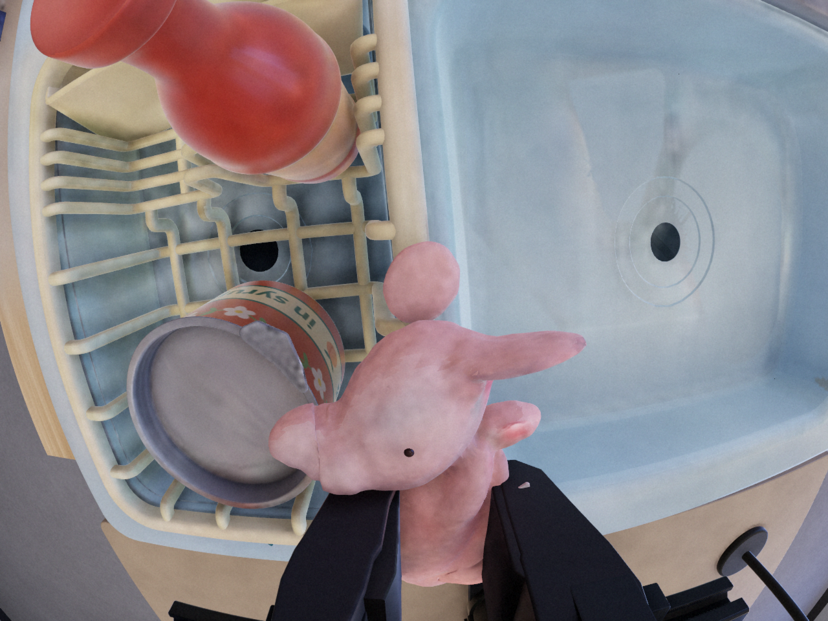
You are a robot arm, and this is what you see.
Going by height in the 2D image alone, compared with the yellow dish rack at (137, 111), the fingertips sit lower.
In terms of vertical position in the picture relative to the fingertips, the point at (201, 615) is further down.
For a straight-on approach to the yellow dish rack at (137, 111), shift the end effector 103 mm left and 107 mm up.
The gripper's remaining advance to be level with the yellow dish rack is 49 mm.
